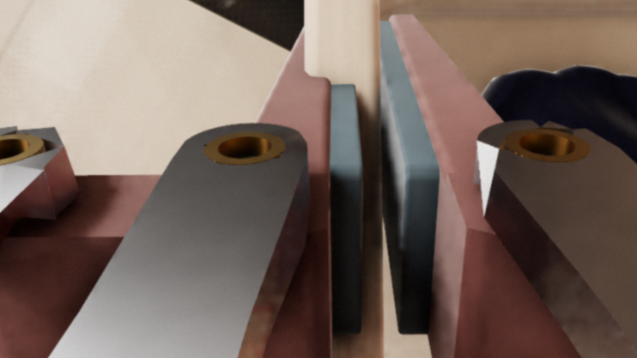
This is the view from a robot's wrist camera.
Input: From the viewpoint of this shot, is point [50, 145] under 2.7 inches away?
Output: yes
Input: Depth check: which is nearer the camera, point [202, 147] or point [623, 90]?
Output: point [202, 147]
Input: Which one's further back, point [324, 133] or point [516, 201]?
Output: point [324, 133]
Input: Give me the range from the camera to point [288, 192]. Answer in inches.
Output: 1.6 inches
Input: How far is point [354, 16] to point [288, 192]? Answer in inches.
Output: 1.8 inches
